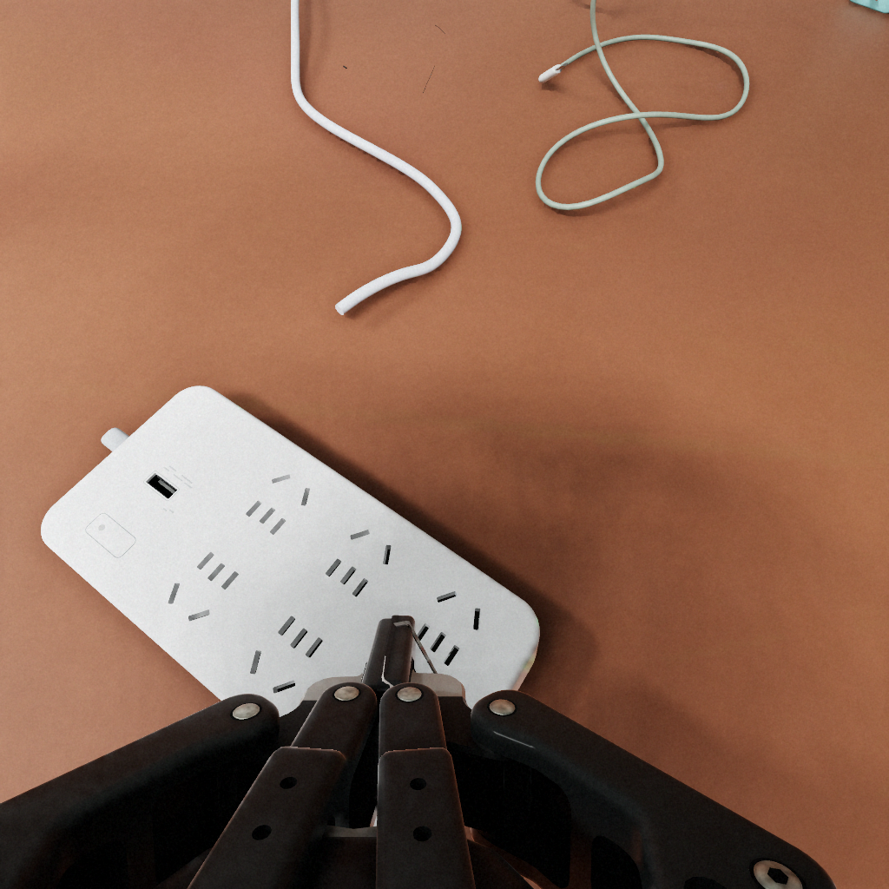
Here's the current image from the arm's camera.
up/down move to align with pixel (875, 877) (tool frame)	Down by 8.6 cm.
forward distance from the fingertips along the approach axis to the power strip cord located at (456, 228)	18.3 cm.
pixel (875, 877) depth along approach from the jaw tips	1.5 cm.
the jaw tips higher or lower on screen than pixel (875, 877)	Higher.
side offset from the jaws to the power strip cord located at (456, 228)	Right by 2.0 cm.
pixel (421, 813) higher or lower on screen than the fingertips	Lower.
